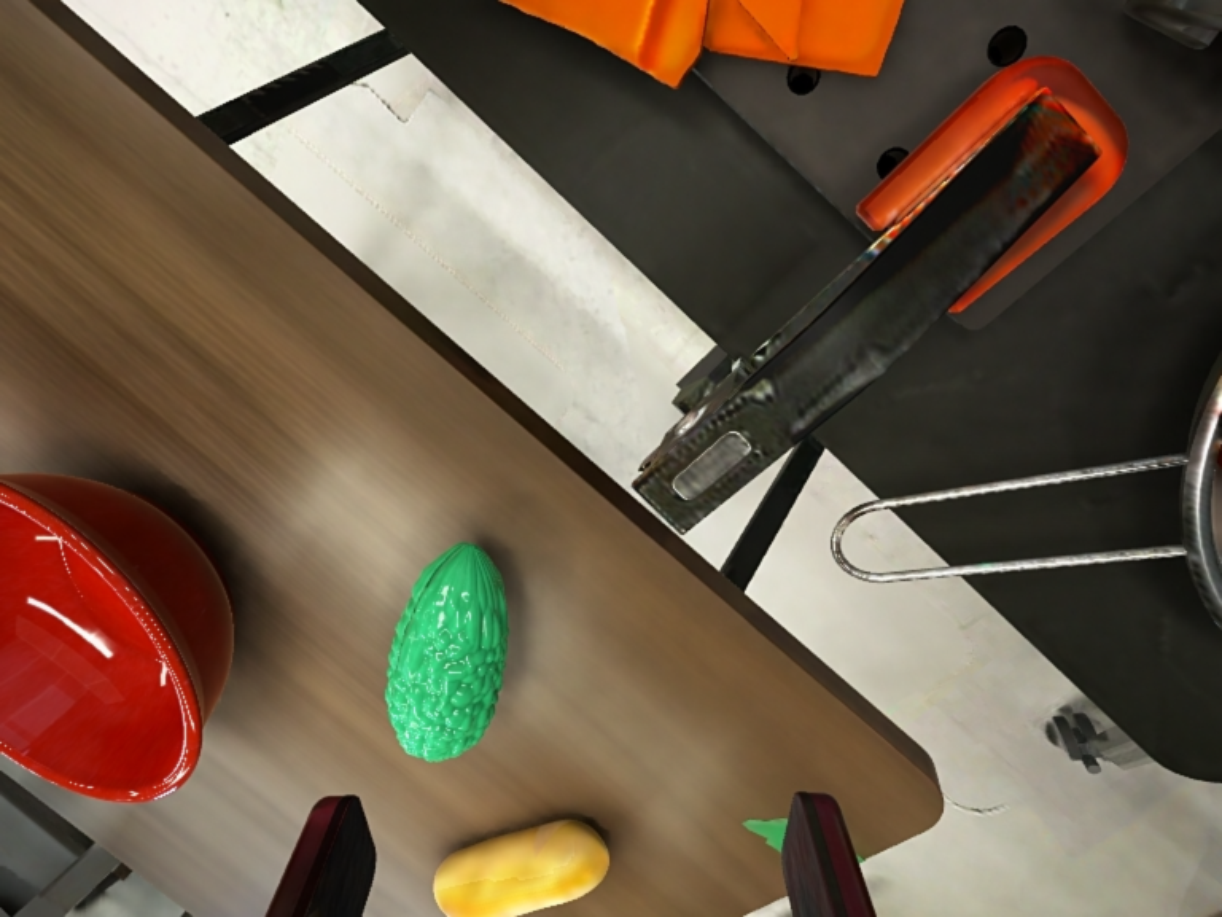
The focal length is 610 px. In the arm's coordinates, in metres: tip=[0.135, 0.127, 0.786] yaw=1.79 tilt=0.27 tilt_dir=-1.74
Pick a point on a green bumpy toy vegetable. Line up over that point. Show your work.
Green bumpy toy vegetable: pixel (457, 593)
Where the gripper would land: (753, 280)
Gap right in the image ≈ -0.067 m
Gap up in the image ≈ -0.023 m
Image right, in the arm's axes = (cos(yaw), sin(yaw)) = (cos(1.79), sin(1.79)) = (-0.217, 0.976)
Image up, in the arm's axes = (-sin(yaw), cos(yaw)) = (-0.976, -0.217)
Move = gap right × image right + gap up × image up = -0.067 × (-0.217, 0.976) + (-0.023) × (-0.976, -0.217) = (0.037, -0.060) m
Target = tip + move = (0.135, 0.127) + (0.037, -0.060) = (0.172, 0.067) m
Distance to move = √(0.037² + (-0.060)²) = 0.070 m
Lined up to begin with (within 0.02 m)? 0.070 ≥ 0.02, so no
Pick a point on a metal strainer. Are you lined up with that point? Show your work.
Metal strainer: pixel (1195, 476)
Where the gripper would land: (753, 280)
Gap right in the image ≈ 0.109 m
Gap up in the image ≈ 0.048 m (measured parallel to the ground, though from here the point appears below the landing spot)
Image right, in the arm's axes = (cos(yaw), sin(yaw)) = (cos(1.79), sin(1.79)) = (-0.217, 0.976)
Image up, in the arm's axes = (-sin(yaw), cos(yaw)) = (-0.976, -0.217)
Move = gap right × image right + gap up × image up = 0.109 × (-0.217, 0.976) + 0.048 × (-0.976, -0.217) = (-0.071, 0.096) m
Target = tip + move = (0.135, 0.127) + (-0.071, 0.096) = (0.064, 0.223) m
Distance to move = √((-0.071)² + 0.096²) = 0.119 m
Lined up (within 0.02 m)? 0.119 ≥ 0.02, so no
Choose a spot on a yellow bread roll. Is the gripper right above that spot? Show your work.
Yellow bread roll: pixel (513, 890)
Where the gripper would land: (753, 280)
Gap right in the image ≈ -0.059 m
Gap up in the image ≈ -0.183 m
Image right, in the arm's axes = (cos(yaw), sin(yaw)) = (cos(1.79), sin(1.79)) = (-0.217, 0.976)
Image up, in the arm's axes = (-sin(yaw), cos(yaw)) = (-0.976, -0.217)
Move = gap right × image right + gap up × image up = -0.059 × (-0.217, 0.976) + (-0.183) × (-0.976, -0.217) = (0.191, -0.018) m
Target = tip + move = (0.135, 0.127) + (0.191, -0.018) = (0.326, 0.109) m
Distance to move = √(0.191² + (-0.018)²) = 0.192 m
Lined up (within 0.02 m)? 0.192 ≥ 0.02, so no
